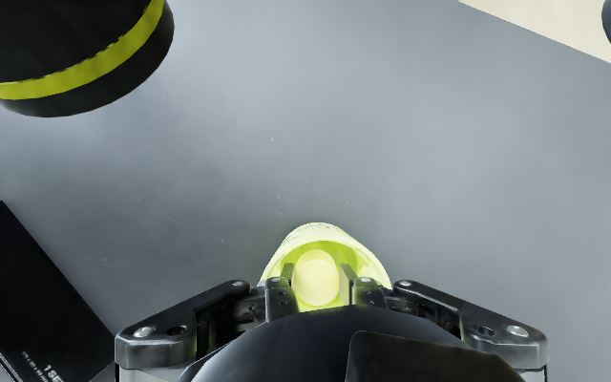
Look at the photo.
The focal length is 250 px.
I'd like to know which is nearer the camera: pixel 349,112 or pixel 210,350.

pixel 210,350

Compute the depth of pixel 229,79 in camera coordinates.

26.1 cm

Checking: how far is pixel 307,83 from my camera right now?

26.0 cm

